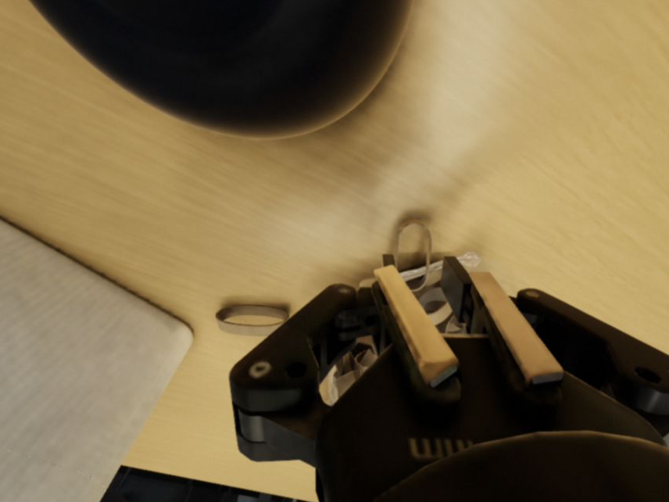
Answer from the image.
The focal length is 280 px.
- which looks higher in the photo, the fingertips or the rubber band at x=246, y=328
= the fingertips
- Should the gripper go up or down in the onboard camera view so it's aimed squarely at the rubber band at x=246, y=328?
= down
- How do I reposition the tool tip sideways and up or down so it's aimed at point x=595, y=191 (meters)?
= right: 0.129 and up: 0.042
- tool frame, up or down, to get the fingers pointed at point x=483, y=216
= up
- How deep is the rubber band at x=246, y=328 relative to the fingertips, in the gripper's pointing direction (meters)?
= 0.039
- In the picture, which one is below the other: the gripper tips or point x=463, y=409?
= point x=463, y=409
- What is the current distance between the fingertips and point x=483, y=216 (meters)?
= 0.071
